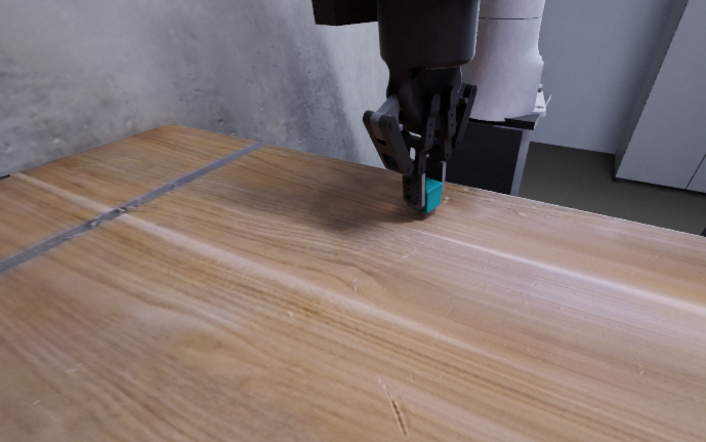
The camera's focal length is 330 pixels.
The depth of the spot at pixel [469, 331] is 218mm.
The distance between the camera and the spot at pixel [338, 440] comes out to 174mm.
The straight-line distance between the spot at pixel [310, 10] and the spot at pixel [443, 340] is 898mm.
